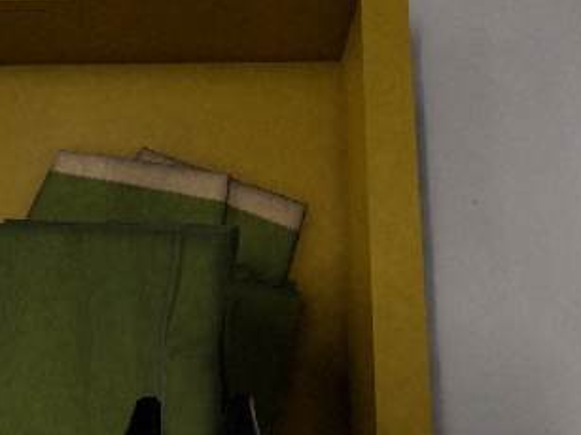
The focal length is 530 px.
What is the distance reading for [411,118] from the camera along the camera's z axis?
0.247 metres

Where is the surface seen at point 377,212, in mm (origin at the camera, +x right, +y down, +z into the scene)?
(36, -1, 235)

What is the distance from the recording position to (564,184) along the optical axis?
1.034ft

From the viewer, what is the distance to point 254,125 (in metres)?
0.307

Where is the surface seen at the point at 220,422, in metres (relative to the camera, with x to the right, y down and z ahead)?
(-0.015, 0.042, 0.104)

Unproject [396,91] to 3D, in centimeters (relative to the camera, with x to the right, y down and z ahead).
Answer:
(4.6, -5.6, 25.0)

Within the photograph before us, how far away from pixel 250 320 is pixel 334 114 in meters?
0.129

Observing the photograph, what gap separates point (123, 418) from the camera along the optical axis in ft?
0.501

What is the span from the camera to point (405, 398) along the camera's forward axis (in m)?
0.217

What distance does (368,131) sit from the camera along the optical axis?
24.4 centimetres

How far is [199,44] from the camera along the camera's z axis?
0.972 feet

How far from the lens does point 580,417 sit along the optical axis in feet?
0.933

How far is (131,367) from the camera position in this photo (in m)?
0.148
